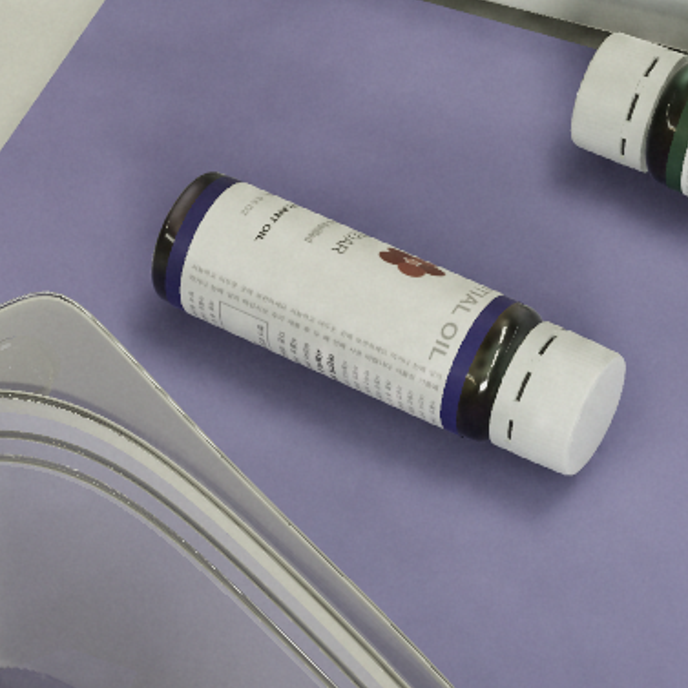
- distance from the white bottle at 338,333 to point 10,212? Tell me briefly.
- Looks like 74 millimeters.
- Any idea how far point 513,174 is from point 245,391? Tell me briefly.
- Best guess: 69 millimeters.
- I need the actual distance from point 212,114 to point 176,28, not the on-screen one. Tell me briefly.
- About 24 millimeters apart.
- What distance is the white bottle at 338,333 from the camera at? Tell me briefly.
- That's 493 millimeters.
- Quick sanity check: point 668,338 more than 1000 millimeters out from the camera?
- no
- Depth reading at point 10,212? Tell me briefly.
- 535 millimeters.
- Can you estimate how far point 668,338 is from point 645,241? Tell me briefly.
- Straight line: 23 millimeters.
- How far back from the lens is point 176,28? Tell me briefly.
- About 566 millimeters.
